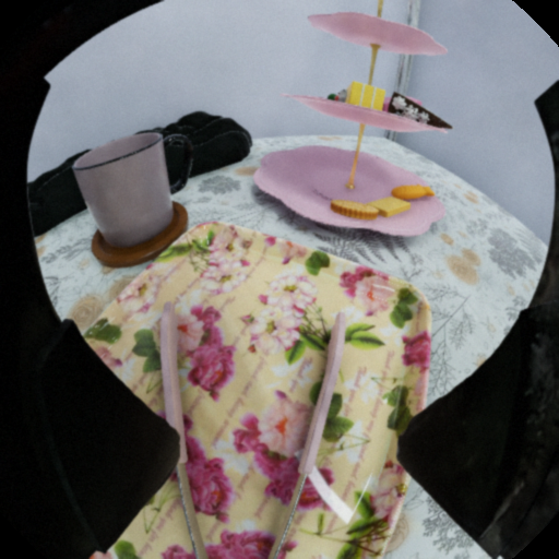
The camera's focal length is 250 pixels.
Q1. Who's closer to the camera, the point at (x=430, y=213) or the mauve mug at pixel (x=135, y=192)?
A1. the mauve mug at pixel (x=135, y=192)

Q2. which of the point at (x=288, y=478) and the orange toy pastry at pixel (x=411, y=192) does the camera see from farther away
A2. the orange toy pastry at pixel (x=411, y=192)

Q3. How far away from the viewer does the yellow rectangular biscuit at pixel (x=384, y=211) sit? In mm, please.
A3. ~250 millimeters

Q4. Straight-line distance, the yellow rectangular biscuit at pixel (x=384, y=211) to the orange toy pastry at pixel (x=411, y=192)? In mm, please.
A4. ~76 millimeters

